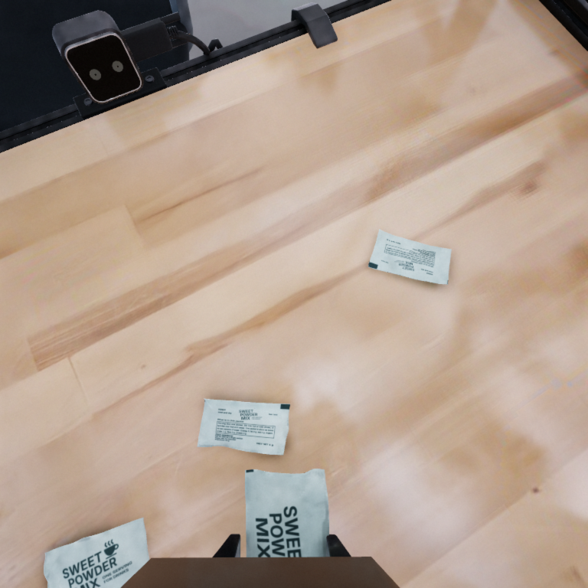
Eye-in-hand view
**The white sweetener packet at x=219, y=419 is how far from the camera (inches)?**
I'd estimate 8.2 in.

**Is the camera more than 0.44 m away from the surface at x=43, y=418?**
no

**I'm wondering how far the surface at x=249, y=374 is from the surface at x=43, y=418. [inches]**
Close to 5.5 in.

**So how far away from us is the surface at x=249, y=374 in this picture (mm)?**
It's about 218 mm away.

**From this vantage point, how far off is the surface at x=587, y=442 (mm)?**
It's roughly 216 mm from the lens.

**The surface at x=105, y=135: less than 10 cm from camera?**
no

